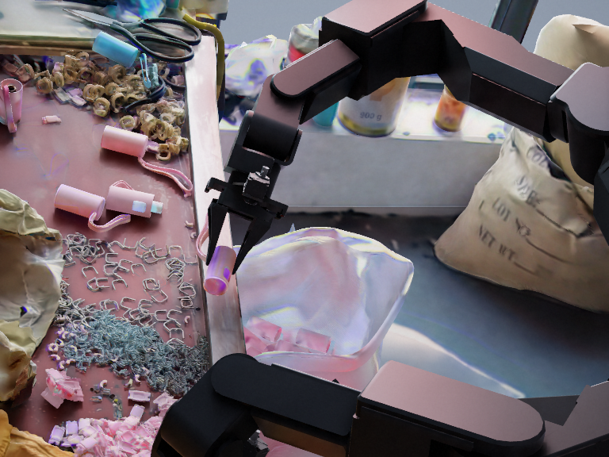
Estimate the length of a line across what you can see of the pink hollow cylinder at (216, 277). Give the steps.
True size ≈ 6.5 cm
Edges: (212, 295), (226, 246)
Apparent size = √((226 - 212)² + (295 - 246)²) = 51 px
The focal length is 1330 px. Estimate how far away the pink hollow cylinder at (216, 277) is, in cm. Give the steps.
Depth = focal length × true size / apparent size = 1330 × 6.5 / 51 = 169.5 cm
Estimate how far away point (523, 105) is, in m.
1.71
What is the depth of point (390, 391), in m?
1.22
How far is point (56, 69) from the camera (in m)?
1.92
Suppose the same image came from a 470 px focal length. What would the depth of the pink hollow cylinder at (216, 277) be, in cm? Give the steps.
Depth = focal length × true size / apparent size = 470 × 6.5 / 51 = 59.9 cm
